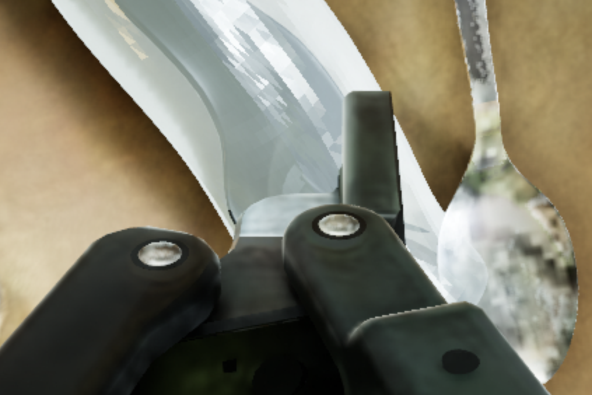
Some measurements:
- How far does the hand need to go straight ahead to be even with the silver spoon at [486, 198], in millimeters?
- around 89 mm
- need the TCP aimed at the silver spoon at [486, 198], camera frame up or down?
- down
